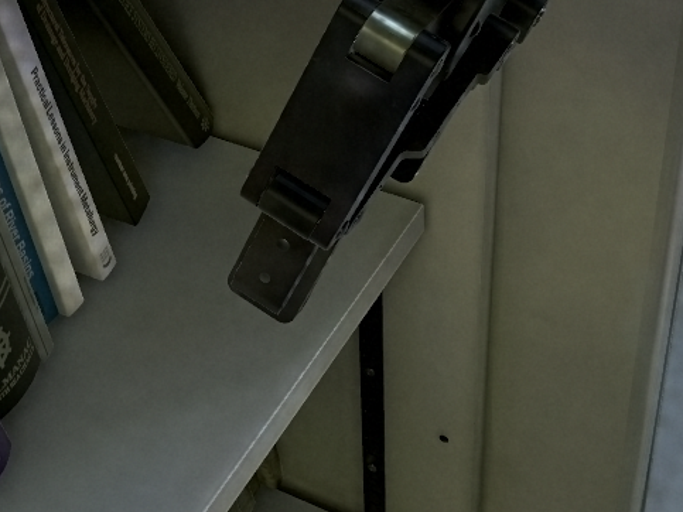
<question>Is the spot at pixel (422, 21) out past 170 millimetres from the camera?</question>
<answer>Yep</answer>
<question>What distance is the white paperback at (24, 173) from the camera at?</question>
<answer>Approx. 713 millimetres</answer>
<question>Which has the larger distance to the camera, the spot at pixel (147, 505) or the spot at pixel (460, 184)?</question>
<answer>The spot at pixel (460, 184)</answer>
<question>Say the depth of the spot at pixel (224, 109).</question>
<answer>Approx. 891 millimetres</answer>
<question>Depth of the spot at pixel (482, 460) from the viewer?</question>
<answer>Approx. 1020 millimetres</answer>
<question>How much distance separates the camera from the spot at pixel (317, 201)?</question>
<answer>Approx. 352 millimetres</answer>
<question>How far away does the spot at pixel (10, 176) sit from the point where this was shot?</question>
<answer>Approx. 712 millimetres</answer>
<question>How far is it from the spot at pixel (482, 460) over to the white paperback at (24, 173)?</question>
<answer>Approx. 434 millimetres</answer>
